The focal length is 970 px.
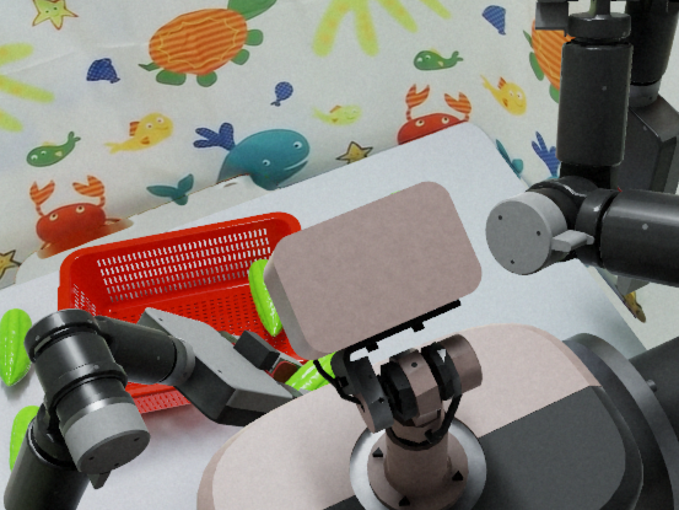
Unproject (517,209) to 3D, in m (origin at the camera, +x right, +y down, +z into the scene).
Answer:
(0.164, -0.042, 0.896)

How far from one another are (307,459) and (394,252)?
0.624 ft

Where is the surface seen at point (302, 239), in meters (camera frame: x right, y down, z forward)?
(-0.020, -0.009, 0.531)

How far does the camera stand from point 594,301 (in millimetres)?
1391

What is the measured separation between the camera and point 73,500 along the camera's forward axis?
83.9 cm

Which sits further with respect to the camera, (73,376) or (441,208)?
(73,376)

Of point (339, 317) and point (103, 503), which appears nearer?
point (339, 317)

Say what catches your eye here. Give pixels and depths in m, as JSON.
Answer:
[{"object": "green bitter melon", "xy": [6, 350], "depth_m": 1.360}]

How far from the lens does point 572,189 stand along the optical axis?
0.921 meters

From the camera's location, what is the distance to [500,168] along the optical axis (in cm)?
156.8

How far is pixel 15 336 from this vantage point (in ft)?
4.511

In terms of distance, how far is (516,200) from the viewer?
89.4 centimetres

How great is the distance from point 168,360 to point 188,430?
46.5cm

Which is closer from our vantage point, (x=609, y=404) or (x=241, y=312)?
(x=609, y=404)

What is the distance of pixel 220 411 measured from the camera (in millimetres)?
892

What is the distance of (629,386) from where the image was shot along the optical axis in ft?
2.268

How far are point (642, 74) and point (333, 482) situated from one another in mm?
559

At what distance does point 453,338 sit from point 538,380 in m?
0.143
